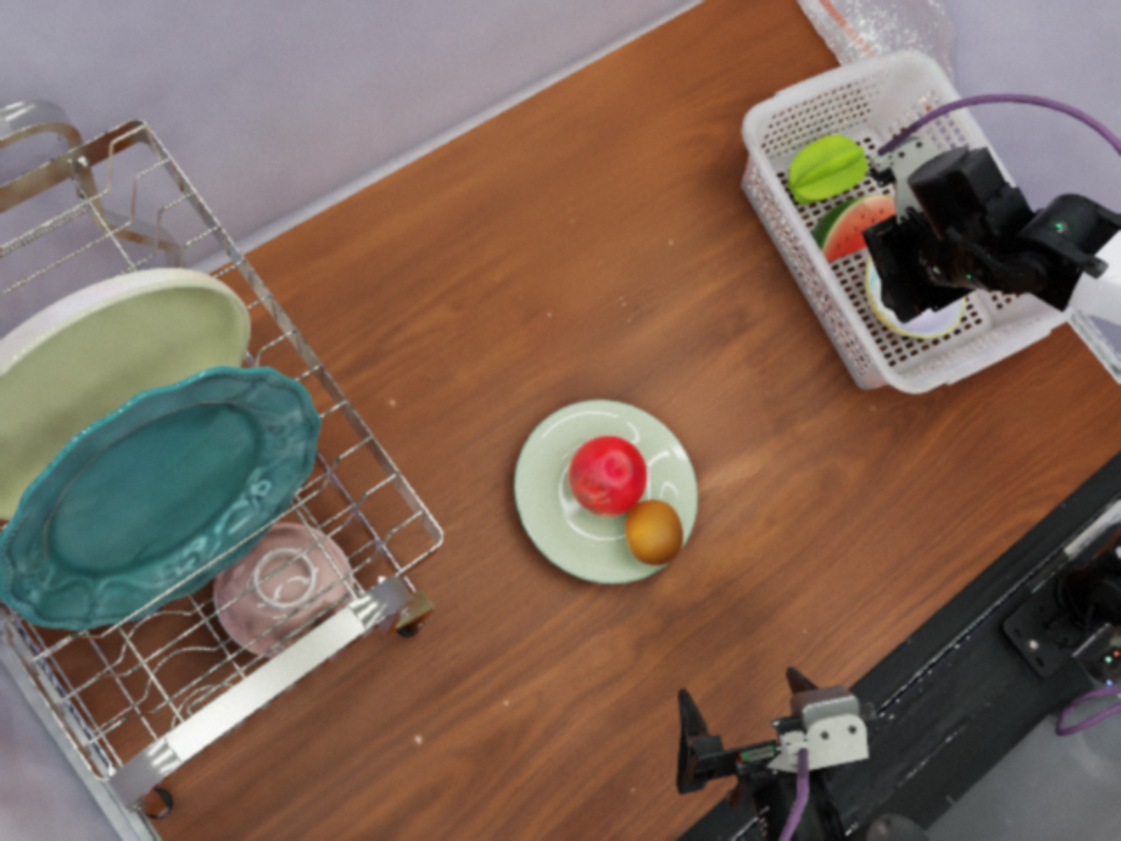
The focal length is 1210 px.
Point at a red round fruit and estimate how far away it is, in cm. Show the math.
Location: (592, 472)
Opposite edges: (567, 476), (647, 476)
Apparent size = 647 - 567 = 80 px
Physical size ≈ 7.7 cm
Distance = focal length * physical size / apparent size = 1210 * 7.7 / 80 = 116.5 cm
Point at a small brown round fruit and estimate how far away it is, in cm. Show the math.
Location: (654, 542)
Opposite edges: (654, 499), (654, 565)
Apparent size = 565 - 499 = 66 px
Physical size ≈ 6.3 cm
Distance = focal length * physical size / apparent size = 1210 * 6.3 / 66 = 115.5 cm
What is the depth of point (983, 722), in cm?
121.7
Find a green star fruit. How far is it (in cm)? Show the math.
Location: (813, 183)
Opposite edges: (788, 187), (865, 149)
Apparent size = sqrt((865 - 788)^2 + (187 - 149)^2) = 86 px
Physical size ≈ 9.4 cm
Distance = focal length * physical size / apparent size = 1210 * 9.4 / 86 = 132.3 cm
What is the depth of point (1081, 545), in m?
1.308
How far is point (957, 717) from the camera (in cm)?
121.4
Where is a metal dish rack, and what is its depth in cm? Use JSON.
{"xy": [163, 754], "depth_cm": 66.0}
